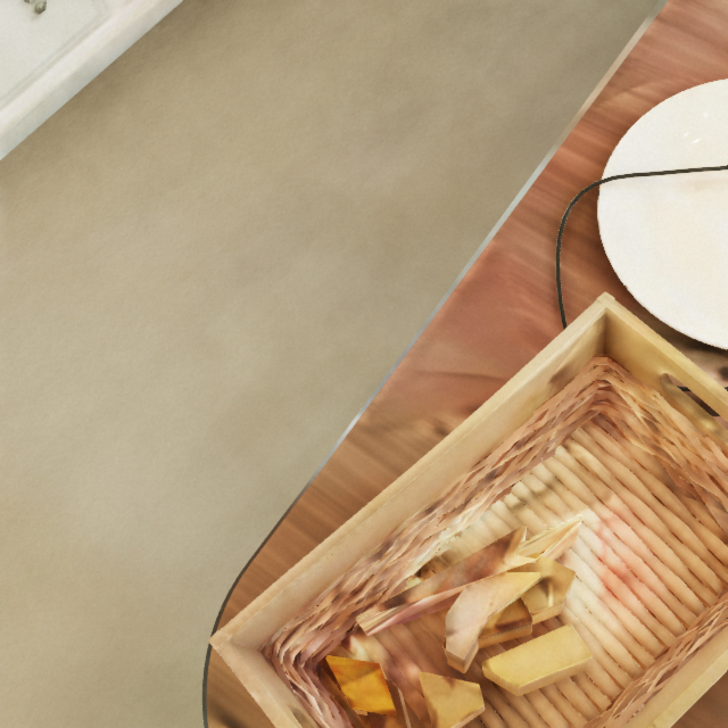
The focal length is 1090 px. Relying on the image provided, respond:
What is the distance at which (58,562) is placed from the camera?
5.152 feet

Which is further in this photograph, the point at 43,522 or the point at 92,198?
the point at 92,198

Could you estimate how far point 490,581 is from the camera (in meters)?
0.659

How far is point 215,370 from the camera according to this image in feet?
5.439

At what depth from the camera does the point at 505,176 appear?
172.4cm

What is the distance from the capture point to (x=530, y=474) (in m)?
0.732

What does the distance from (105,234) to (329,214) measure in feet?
1.216

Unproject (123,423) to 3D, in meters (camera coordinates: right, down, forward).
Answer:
(-0.363, 0.090, 1.643)

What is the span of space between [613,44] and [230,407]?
866mm

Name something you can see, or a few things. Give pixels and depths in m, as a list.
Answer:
- block [361, 686]: 0.664 m

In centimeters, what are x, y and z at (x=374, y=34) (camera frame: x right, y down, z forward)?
(1.9, -56.5, 186.9)

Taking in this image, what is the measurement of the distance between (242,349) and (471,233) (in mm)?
396

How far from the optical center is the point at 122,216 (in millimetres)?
1790

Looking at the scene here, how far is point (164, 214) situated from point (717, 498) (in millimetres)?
1268

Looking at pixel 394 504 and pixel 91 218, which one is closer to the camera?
pixel 394 504

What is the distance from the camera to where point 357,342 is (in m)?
1.644

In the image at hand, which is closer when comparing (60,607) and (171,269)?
(60,607)

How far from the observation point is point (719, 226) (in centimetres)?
78.4
